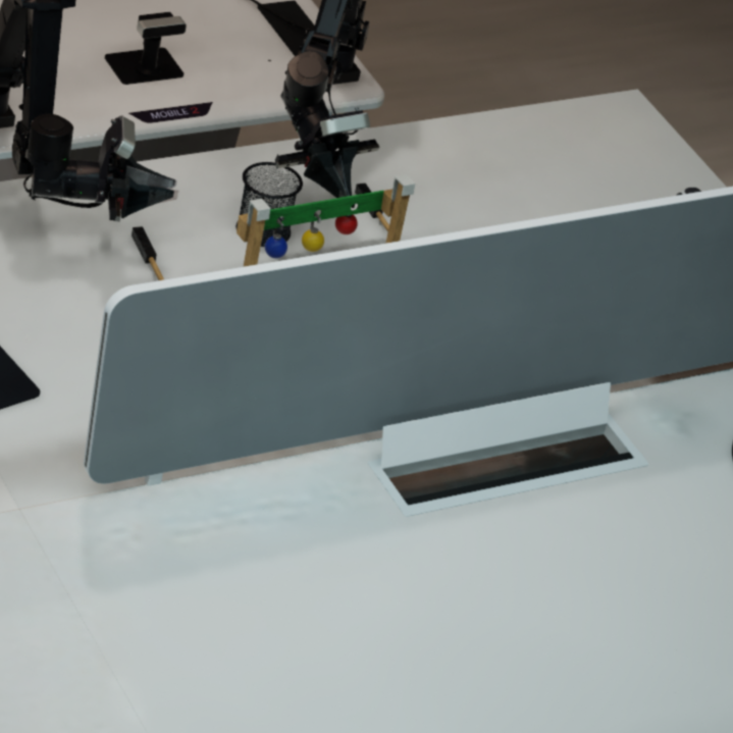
The Euclidean distance from the pole at [142, 234] to the green crossbar at [341, 208] measures 0.31 m.
The range from the camera to the green crossbar at [341, 208] is 4.46 m.
From the lens, the black basket at [291, 195] is about 4.53 m away.
The pole at [142, 234] has a depth from the camera of 4.53 m.
Relative to the camera, the trestle at [401, 205] sits at a depth of 4.46 m.
The camera sees point [39, 447] at a depth of 4.14 m.
Along the camera's viewing axis, point [694, 201] is 4.26 m out.
